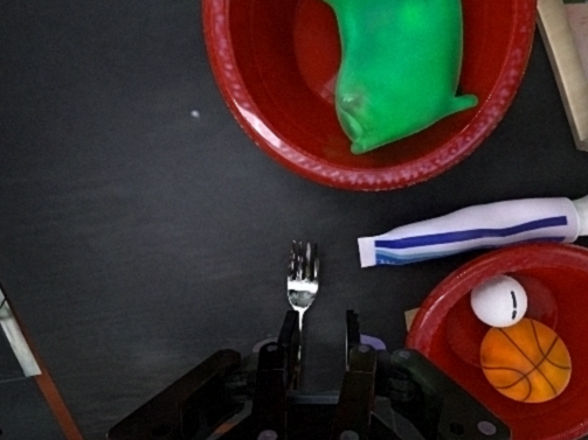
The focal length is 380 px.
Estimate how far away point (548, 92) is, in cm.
26.4
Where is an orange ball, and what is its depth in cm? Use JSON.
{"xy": [530, 375], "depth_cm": 26.5}
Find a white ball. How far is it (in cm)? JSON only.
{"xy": [500, 293], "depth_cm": 27.3}
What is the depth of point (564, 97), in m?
0.261
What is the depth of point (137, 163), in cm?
27.9
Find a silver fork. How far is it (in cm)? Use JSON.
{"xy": [301, 298], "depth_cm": 30.8}
